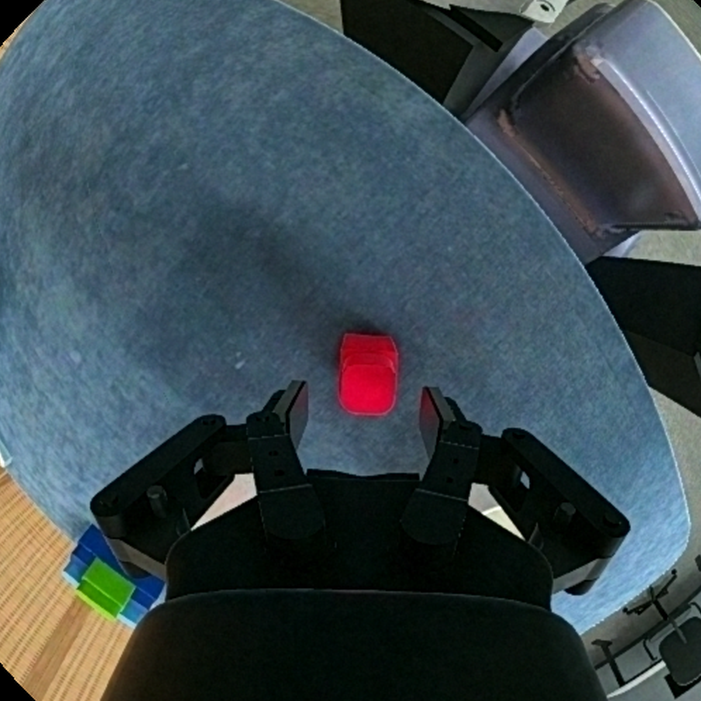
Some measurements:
viewer distance to the red block @ 377,372: 168 mm.
distance camera to the green block @ 97,589: 243 mm.
point 186,387 camera range: 239 mm.
point 545,294 distance from lens: 206 mm.
point 85,111 depth: 175 mm.
viewer distance to point 369,86: 173 mm.
